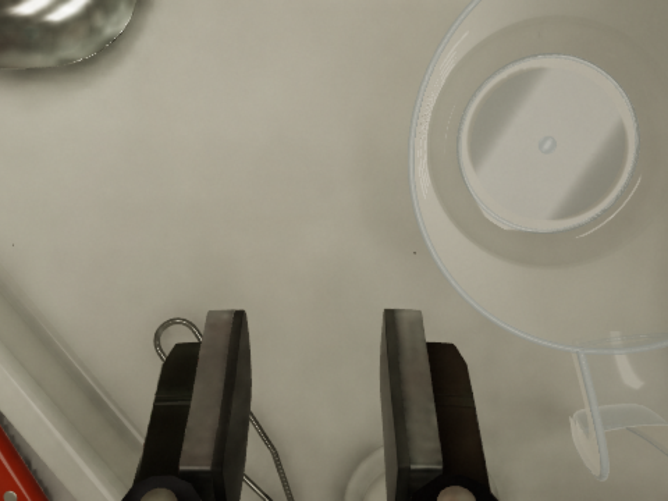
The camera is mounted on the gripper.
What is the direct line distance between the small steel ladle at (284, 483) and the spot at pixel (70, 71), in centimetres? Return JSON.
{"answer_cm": 14.9}

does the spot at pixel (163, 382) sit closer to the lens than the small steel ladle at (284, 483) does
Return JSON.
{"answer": true}

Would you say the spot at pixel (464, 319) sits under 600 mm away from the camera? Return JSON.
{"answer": true}

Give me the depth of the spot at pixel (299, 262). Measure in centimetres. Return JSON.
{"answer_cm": 25.9}

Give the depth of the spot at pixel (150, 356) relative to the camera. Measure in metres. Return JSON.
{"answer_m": 0.269}

